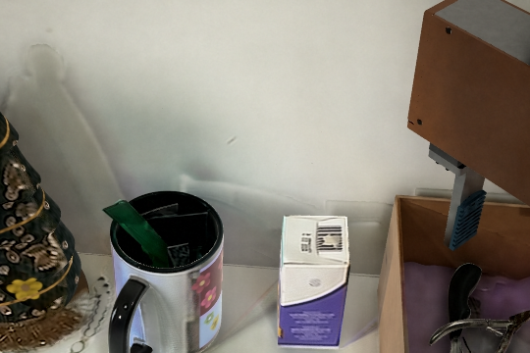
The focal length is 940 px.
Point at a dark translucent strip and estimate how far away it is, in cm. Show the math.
Pixel: (158, 212)
Edges: (142, 216), (177, 209)
Span in pixels = √((177 − 142)² + (216 − 209)²) = 36 px
True span ≈ 2.6 cm
Distance = focal length × true span ÷ span in pixels = 940 × 2.6 ÷ 36 = 67.9 cm
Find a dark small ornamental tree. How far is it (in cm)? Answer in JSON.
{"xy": [20, 278], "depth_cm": 69.2}
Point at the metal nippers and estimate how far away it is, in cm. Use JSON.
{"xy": [517, 323], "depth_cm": 69.1}
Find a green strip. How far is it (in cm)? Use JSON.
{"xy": [129, 220], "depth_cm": 67.4}
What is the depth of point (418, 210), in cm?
69.9
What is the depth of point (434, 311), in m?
0.702
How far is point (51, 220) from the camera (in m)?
0.685
